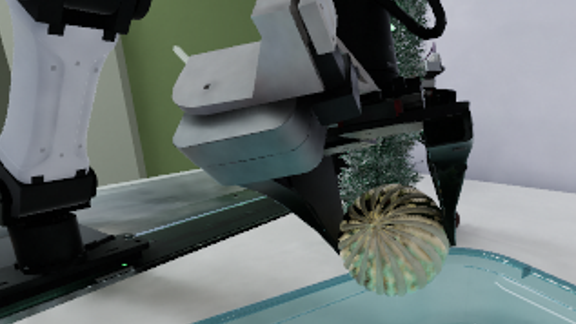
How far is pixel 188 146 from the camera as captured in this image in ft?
0.41

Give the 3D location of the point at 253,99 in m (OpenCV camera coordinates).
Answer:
(-0.007, -0.018, 0.120)

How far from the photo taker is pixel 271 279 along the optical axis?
50.6 cm

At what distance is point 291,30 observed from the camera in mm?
100

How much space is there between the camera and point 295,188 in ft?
0.69

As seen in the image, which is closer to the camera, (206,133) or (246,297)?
(206,133)

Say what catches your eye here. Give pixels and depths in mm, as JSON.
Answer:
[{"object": "striped ball ornament", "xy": [387, 219], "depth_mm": 204}]

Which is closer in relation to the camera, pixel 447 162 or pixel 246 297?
pixel 447 162

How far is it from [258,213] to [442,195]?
622mm

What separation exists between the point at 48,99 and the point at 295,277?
0.32 m

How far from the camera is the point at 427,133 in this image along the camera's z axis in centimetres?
14.5

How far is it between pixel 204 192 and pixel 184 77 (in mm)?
880

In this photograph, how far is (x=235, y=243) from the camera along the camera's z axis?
2.131 ft

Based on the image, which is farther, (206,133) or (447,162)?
(447,162)

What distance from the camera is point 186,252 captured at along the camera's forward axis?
2.106 feet

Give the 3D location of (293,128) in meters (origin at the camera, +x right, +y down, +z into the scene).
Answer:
(0.004, -0.009, 0.113)

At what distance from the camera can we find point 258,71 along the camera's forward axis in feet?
0.37

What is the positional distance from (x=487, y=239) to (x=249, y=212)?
49.3 centimetres
